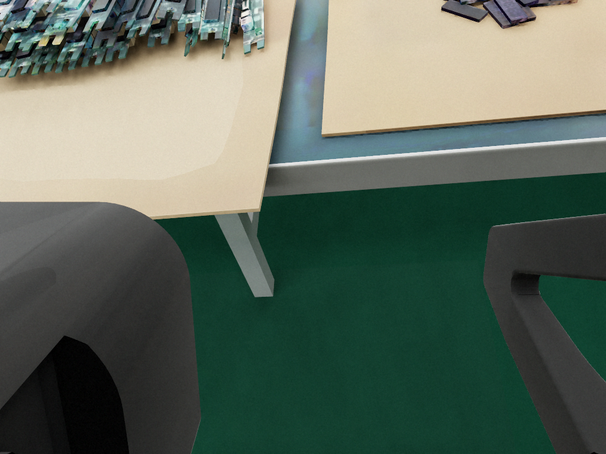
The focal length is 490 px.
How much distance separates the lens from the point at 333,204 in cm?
117.1

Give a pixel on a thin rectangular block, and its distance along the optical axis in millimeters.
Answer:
(505, 5), 303 millimeters

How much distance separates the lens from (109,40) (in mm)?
315

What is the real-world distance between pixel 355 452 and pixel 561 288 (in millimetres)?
507

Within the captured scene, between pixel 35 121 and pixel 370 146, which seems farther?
pixel 35 121

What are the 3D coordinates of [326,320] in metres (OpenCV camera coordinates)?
(0.047, 0.189, 1.002)

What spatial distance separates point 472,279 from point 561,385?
971 mm

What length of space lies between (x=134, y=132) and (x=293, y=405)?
73.6cm

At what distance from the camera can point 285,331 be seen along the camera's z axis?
1.00 metres

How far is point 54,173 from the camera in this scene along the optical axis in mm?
283

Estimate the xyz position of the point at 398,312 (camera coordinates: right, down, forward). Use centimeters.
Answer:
(19.1, 17.1, 98.8)

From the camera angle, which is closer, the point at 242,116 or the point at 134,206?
the point at 134,206

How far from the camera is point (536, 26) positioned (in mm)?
294

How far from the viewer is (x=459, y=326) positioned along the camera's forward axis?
37.52 inches

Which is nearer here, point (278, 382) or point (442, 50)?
point (442, 50)

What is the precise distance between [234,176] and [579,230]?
19.7 centimetres

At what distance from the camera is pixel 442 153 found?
253 mm

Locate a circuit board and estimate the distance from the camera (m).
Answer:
(250, 35), 0.325 m

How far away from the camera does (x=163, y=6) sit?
31.6 centimetres
